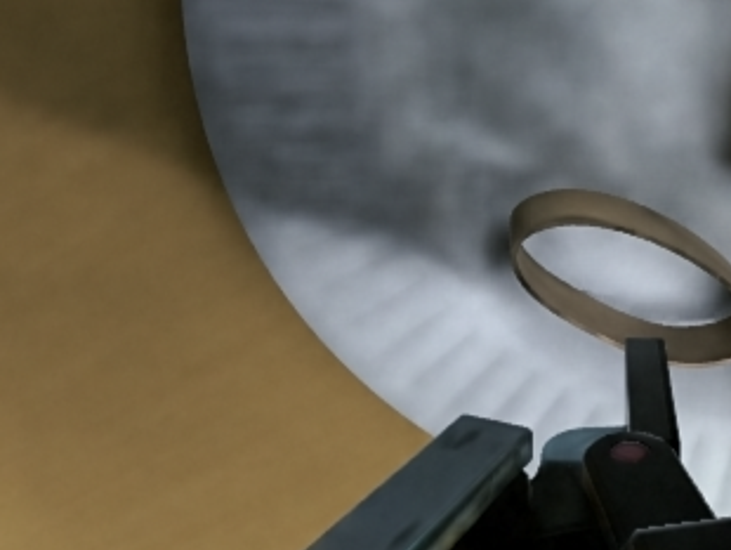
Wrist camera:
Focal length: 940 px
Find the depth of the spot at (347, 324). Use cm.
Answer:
approx. 19.2 centimetres
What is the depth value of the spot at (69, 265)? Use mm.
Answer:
approx. 216 millimetres
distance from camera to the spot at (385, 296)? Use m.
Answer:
approx. 0.189 metres
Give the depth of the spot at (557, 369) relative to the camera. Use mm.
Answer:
approx. 196 millimetres
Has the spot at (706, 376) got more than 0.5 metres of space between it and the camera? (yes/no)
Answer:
no
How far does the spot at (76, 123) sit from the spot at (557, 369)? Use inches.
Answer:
approx. 4.2 inches
